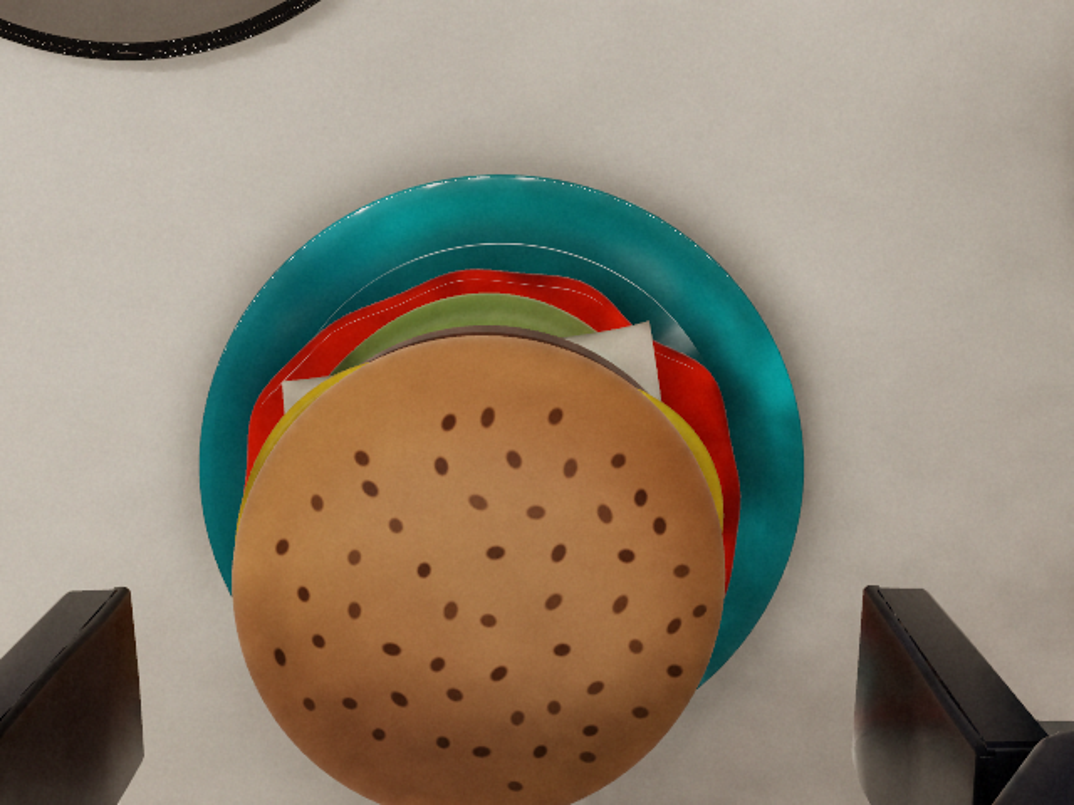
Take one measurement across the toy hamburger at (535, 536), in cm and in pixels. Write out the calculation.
Real size ≈ 6.5 cm
Edge pixels: (234, 536), (736, 536)
Apparent size = 736 - 234 = 502 px
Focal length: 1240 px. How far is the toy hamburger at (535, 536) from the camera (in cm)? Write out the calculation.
Depth = focal length × real size / apparent size = 1240 × 6.5 / 502 = 16.1 cm
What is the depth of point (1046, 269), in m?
0.210
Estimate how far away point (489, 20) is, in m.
0.201
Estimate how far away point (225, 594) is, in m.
0.221
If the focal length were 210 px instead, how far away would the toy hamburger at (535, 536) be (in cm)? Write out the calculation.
Depth = focal length × real size / apparent size = 210 × 6.5 / 502 = 2.7 cm
